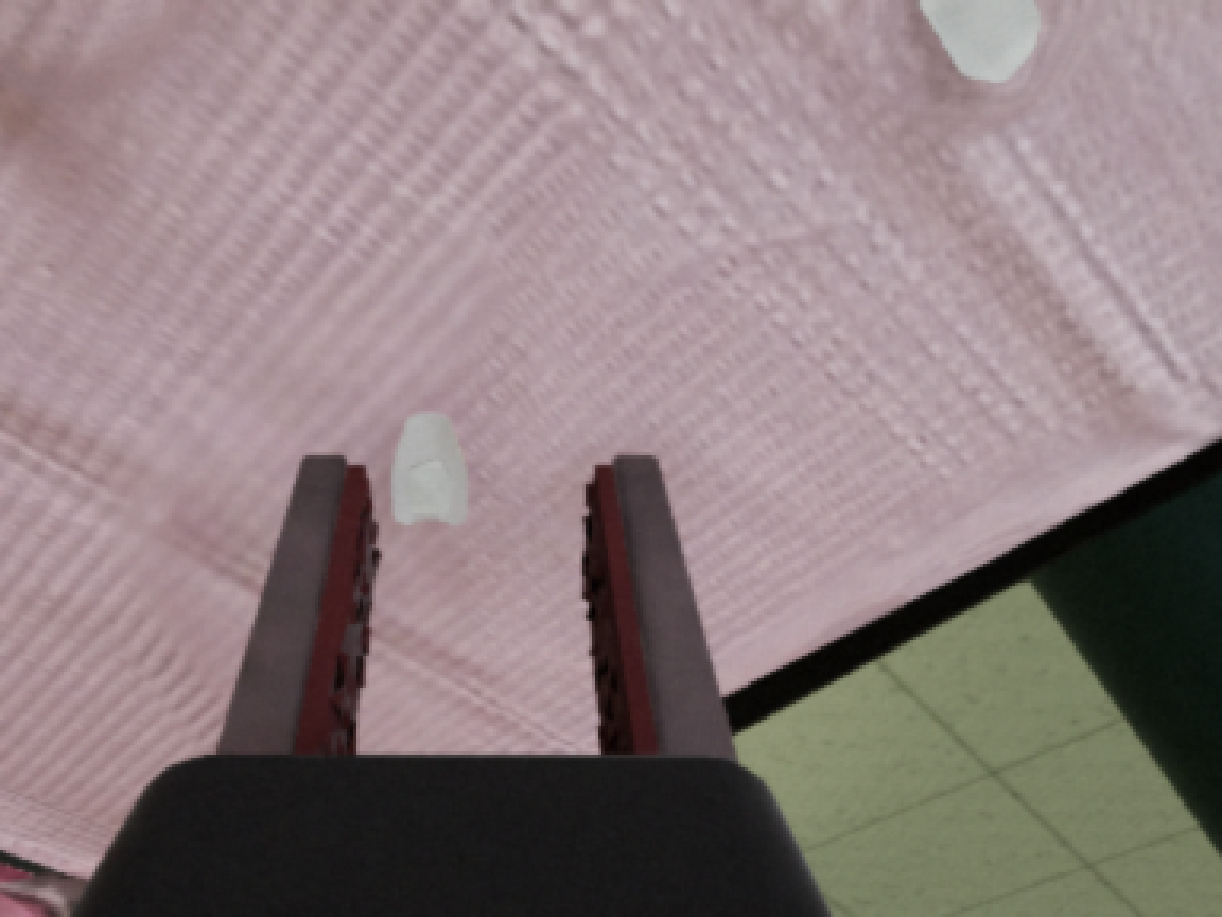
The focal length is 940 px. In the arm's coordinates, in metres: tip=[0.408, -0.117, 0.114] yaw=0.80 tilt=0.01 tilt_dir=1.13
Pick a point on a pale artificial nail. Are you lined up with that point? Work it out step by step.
Pale artificial nail: pixel (421, 447)
Spot straight below the gripper: (479, 416)
Error right in the image ≈ -0.008 m
Error up in the image ≈ -0.003 m
Image right, in the arm's axes = (cos(yaw), sin(yaw)) = (cos(0.80), sin(0.80)) = (0.697, 0.717)
Image up, in the arm's axes = (-sin(yaw), cos(yaw)) = (-0.717, 0.697)
Move = error right × image right + error up × image up = -0.008 × (0.697, 0.717) + (-0.003) × (-0.717, 0.697) = (-0.003, -0.008) m
Target = tip + move = (0.408, -0.117) + (-0.003, -0.008) = (0.405, -0.125) m
Length of the move = √((-0.003)² + (-0.008)²) = 0.009 m
Lined up (within 0.02 m)? 0.009 < 0.02, so yes
